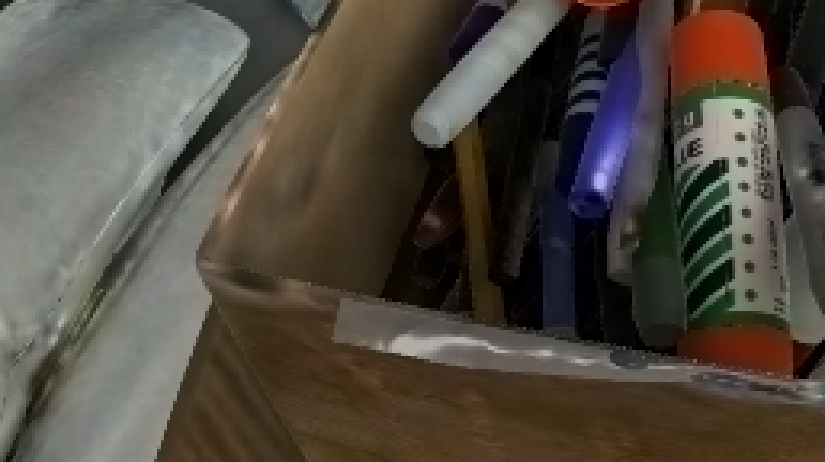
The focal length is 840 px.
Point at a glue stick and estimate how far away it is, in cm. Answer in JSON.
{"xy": [755, 322], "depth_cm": 17.0}
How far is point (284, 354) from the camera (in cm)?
13.6
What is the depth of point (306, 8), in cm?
101.2
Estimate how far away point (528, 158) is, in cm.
21.5
